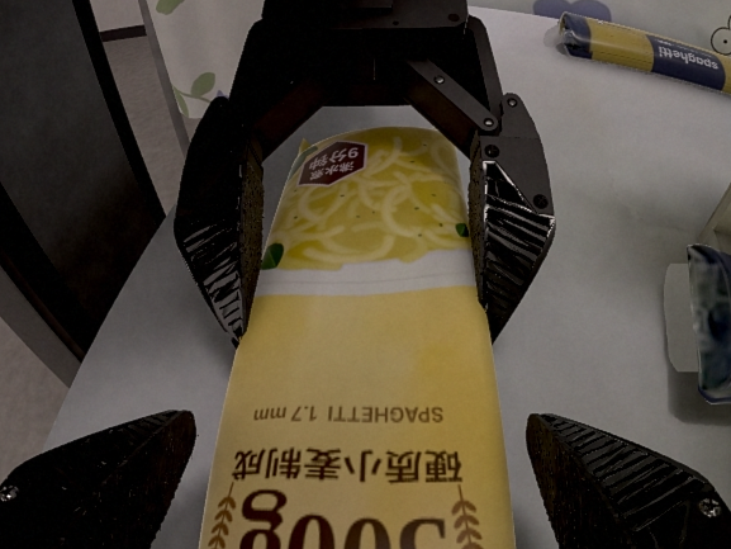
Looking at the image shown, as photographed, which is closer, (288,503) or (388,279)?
(288,503)

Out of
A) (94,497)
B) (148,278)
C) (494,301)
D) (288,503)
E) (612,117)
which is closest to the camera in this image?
(94,497)

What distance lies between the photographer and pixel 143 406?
7.76 inches

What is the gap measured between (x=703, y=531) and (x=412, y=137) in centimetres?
19.1

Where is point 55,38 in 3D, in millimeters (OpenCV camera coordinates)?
(-188, -146, 229)

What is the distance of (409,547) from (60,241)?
284 mm

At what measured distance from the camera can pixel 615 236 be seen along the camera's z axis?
0.255m

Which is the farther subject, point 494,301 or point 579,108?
point 579,108

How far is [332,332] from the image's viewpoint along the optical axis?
0.472ft

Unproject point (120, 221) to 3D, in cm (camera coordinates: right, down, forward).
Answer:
(-18.5, -4.2, 33.4)

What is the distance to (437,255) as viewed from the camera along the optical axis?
164mm

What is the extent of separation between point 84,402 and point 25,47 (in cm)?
20.0

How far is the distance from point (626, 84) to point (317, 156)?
0.342 metres

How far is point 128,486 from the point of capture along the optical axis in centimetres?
9.0

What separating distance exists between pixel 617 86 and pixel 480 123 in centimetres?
31.3

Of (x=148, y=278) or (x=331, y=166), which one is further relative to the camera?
(x=148, y=278)

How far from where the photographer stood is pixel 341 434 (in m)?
0.121

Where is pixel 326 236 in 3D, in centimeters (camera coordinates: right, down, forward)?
(-1.4, -1.4, 17.4)

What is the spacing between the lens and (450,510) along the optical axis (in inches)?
4.16

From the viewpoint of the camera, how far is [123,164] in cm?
32.5

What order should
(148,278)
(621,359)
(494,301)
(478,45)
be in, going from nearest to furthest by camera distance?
(494,301)
(478,45)
(621,359)
(148,278)

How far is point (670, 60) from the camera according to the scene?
0.391 metres

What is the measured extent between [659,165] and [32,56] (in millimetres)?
418
